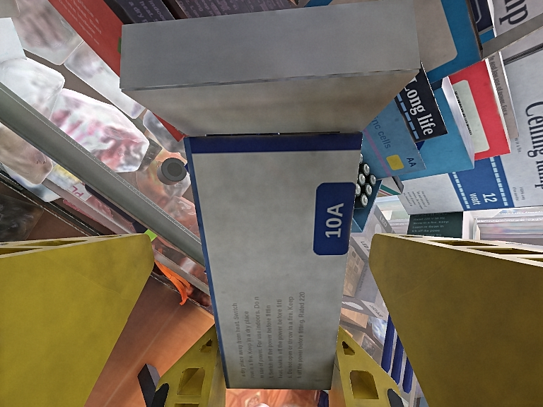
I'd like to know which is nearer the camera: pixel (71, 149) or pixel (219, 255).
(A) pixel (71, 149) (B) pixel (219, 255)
(B) pixel (219, 255)
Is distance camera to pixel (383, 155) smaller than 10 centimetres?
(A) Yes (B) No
(B) No
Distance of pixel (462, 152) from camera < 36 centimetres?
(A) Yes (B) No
(A) Yes
